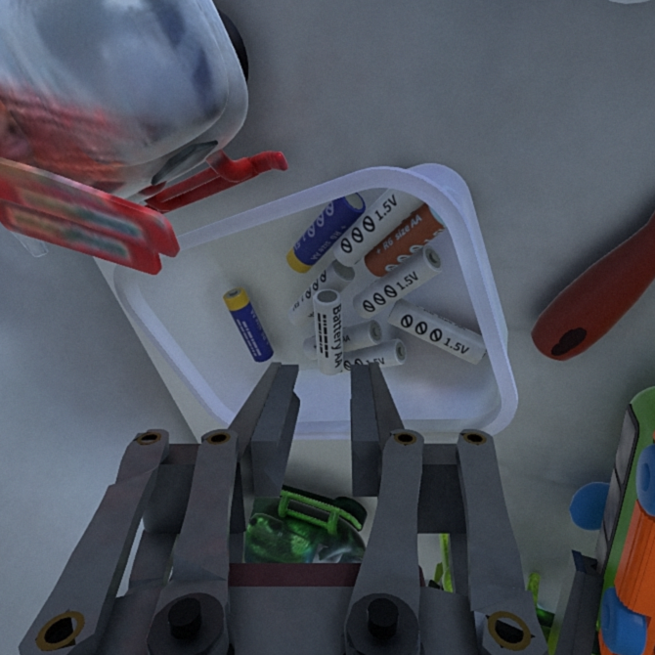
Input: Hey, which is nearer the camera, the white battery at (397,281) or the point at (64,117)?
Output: The point at (64,117).
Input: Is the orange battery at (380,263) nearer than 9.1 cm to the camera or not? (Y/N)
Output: N.
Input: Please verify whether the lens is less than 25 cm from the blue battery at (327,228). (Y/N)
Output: Y.
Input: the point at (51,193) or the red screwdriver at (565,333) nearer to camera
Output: The point at (51,193).
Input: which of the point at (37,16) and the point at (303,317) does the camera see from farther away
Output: The point at (303,317).
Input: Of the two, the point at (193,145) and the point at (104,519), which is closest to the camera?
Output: The point at (104,519).
